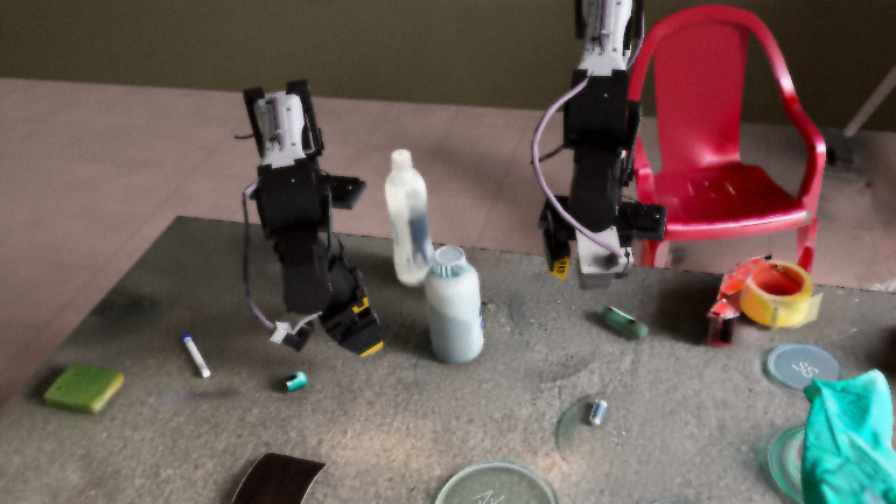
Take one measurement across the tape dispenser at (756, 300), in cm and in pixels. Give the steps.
Real size ≈ 9.8 cm
Edge pixels: (746, 260), (763, 324)
Size in pixels = √((763 - 746)² + (324 - 260)²) = 66 px
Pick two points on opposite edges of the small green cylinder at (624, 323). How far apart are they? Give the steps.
Real size ≈ 7.6 cm
Edge pixels: (601, 310), (646, 335)
Size in pixels = √((646 - 601)² + (335 - 310)²) = 51 px
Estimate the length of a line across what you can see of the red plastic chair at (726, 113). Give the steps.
Real size ≈ 60.9 cm
Edge pixels: (721, 239), (732, 7)
Size in pixels = √((732 - 721)² + (239 - 7)²) = 232 px
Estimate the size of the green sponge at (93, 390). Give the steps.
Real size ≈ 9.1 cm
Edge pixels: (53, 383), (115, 394)
Size in pixels = √((115 - 53)² + (394 - 383)²) = 63 px
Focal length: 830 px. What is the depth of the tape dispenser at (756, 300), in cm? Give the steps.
Depth = focal length · real size / size in pixels = 830 · 9.8 / 66 = 123.2 cm
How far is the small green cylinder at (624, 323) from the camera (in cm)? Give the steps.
Depth = focal length · real size / size in pixels = 830 · 7.6 / 51 = 123.7 cm
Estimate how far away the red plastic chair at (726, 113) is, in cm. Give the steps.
Depth = focal length · real size / size in pixels = 830 · 60.9 / 232 = 217.9 cm
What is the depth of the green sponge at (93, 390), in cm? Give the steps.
Depth = focal length · real size / size in pixels = 830 · 9.1 / 63 = 119.9 cm
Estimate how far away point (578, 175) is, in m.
0.939
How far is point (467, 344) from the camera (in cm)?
115.7
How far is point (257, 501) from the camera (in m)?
1.000
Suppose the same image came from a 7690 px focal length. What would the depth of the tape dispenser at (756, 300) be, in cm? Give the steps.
Depth = focal length · real size / size in pixels = 7690 · 9.8 / 66 = 1141.8 cm
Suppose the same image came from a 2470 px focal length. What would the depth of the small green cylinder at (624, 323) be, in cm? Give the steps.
Depth = focal length · real size / size in pixels = 2470 · 7.6 / 51 = 368.1 cm
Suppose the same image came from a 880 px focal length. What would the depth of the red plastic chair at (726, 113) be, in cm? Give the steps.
Depth = focal length · real size / size in pixels = 880 · 60.9 / 232 = 231.0 cm
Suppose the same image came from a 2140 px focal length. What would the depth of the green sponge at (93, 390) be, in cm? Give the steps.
Depth = focal length · real size / size in pixels = 2140 · 9.1 / 63 = 309.1 cm
